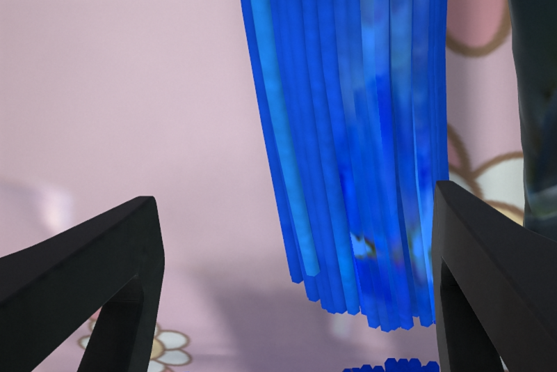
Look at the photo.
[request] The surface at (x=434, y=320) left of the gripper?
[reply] No.
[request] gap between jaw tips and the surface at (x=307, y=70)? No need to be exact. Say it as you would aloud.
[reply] Eight centimetres.
